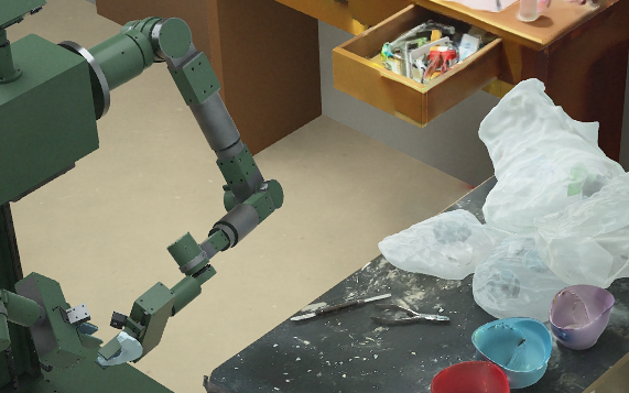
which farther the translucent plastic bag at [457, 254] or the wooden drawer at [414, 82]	the wooden drawer
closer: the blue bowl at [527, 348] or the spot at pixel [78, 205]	the blue bowl at [527, 348]
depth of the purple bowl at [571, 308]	271 cm
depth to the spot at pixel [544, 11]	374 cm
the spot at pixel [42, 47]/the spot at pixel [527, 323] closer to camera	the spot at pixel [527, 323]
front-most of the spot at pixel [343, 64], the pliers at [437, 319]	the pliers at [437, 319]
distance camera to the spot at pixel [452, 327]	272 cm
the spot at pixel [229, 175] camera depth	329 cm
